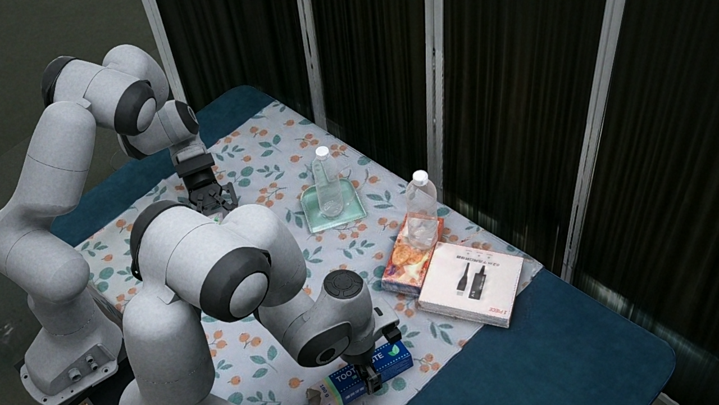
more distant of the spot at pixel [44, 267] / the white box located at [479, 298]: white box located at [479, 298]
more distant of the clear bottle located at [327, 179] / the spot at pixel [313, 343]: clear bottle located at [327, 179]
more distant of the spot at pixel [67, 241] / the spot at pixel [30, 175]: spot at pixel [67, 241]
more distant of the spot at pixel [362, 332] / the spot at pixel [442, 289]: spot at pixel [442, 289]
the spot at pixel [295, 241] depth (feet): 4.1
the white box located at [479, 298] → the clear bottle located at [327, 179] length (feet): 1.4
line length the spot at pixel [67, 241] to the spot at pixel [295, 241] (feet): 3.3
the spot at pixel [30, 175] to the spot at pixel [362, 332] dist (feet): 2.2
